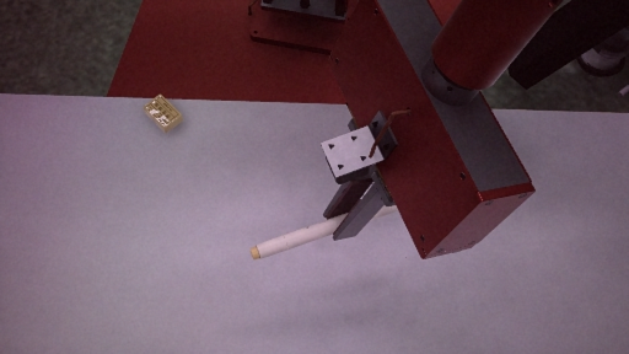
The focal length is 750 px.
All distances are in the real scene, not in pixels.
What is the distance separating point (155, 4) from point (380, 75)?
0.894 m

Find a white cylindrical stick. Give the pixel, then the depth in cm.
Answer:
(329, 228), 58.9 cm

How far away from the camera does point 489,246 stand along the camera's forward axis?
0.678 metres

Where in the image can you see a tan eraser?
(171,114)

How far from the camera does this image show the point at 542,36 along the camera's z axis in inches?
56.47

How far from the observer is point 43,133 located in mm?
715

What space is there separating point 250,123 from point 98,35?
0.970 m

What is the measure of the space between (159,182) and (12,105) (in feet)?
0.554

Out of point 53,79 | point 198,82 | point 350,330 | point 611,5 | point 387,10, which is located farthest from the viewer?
point 53,79

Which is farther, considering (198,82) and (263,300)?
(198,82)

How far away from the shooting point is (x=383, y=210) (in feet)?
1.961

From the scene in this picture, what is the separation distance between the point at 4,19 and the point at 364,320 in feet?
4.140

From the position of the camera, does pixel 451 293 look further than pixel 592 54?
No

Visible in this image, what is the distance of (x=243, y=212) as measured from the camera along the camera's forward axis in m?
0.685

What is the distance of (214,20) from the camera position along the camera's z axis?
127.6 cm

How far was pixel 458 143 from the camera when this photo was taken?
434 mm

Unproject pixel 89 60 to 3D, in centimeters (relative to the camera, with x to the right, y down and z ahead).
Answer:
(-46.5, -23.9, 155.0)

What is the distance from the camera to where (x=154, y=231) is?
2.211 ft

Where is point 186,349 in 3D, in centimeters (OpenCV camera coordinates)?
(-10.7, 14.4, 62.8)
